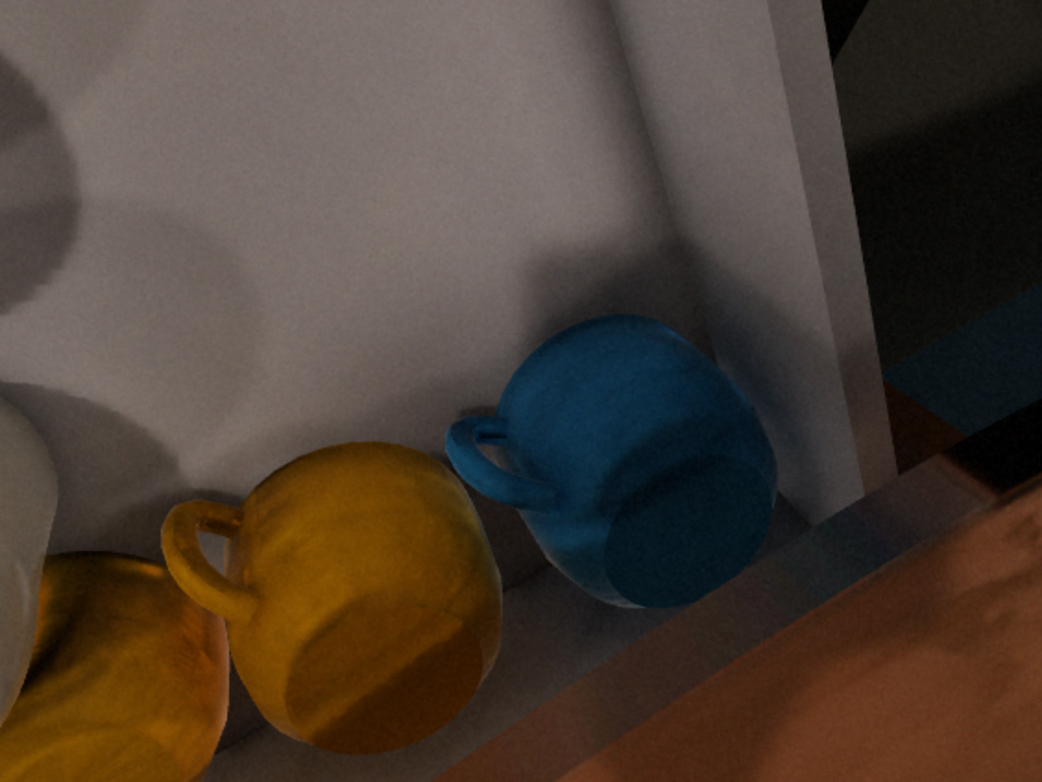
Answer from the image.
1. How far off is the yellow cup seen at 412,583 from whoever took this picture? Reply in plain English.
About 25.9 centimetres from the camera.
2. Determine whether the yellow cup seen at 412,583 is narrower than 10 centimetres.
yep
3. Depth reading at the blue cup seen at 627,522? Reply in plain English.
About 26.5 centimetres from the camera.
